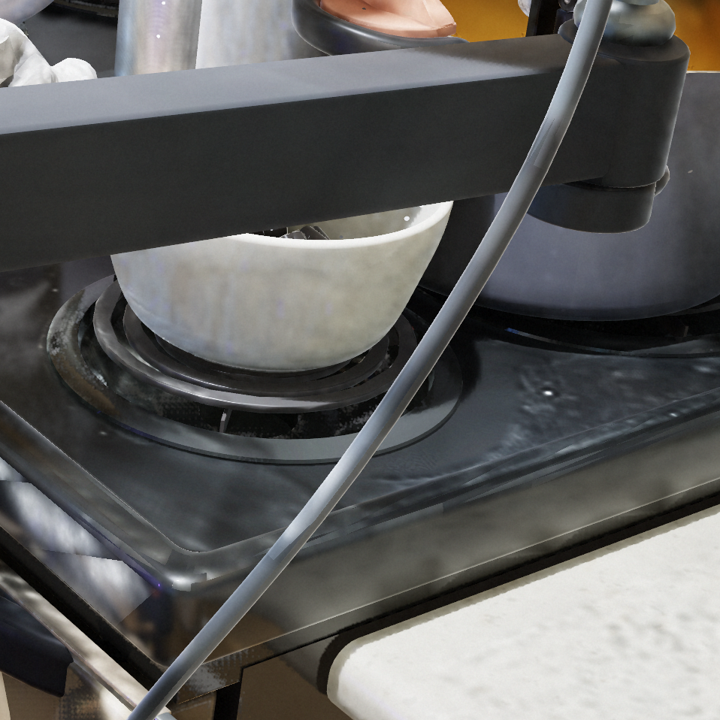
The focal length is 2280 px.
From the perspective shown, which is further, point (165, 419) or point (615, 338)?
point (615, 338)

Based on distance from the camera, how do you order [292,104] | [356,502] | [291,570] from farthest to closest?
[356,502]
[291,570]
[292,104]

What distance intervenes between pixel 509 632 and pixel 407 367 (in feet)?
1.85

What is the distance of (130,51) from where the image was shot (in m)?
1.24

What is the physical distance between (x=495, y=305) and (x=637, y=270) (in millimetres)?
68

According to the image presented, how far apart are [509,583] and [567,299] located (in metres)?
0.15

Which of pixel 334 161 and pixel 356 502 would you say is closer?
pixel 334 161

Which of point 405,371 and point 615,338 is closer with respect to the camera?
point 405,371

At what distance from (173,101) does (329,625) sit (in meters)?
0.56

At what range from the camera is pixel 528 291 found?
1.06 metres

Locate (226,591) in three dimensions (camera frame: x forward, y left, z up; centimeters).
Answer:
(85.1, 5.0, -8.7)

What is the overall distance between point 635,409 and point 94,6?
20.71 inches

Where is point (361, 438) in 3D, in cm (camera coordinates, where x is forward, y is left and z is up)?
(39.2, 0.0, -1.4)

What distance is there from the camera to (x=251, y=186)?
1.251ft

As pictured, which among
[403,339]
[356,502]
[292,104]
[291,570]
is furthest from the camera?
[403,339]

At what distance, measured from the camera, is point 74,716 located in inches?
35.34

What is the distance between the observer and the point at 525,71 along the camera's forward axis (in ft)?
1.37

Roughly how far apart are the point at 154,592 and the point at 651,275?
32.8 centimetres

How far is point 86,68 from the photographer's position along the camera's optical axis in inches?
44.72

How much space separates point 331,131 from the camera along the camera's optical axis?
388 millimetres

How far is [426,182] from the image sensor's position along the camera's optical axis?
40.9 cm

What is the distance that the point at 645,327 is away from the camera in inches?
46.53

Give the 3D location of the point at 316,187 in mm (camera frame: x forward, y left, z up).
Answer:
(391, 8, 30)
